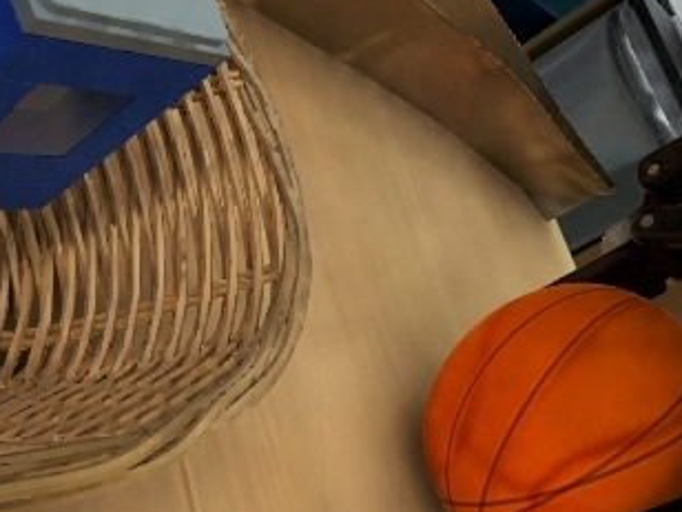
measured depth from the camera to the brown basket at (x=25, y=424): 0.125 metres
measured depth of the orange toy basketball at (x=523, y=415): 0.214 metres
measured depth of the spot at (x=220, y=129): 0.168 metres
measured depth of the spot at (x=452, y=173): 0.380 metres
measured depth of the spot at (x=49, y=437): 0.116 metres
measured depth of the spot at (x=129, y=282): 0.160 metres
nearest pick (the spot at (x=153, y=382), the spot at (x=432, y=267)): the spot at (x=153, y=382)
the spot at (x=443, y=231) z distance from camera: 0.344 metres
